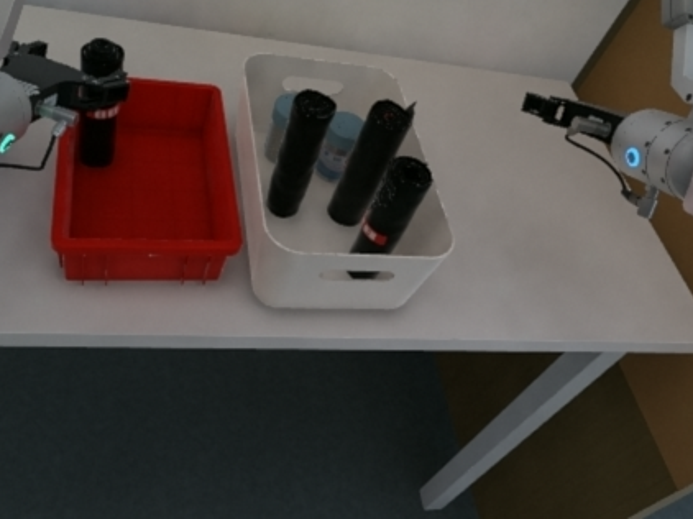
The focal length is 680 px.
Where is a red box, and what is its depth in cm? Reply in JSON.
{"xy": [161, 192], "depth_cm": 76.1}
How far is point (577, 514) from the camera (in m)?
1.112
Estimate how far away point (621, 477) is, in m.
1.024
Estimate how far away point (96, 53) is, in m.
0.654
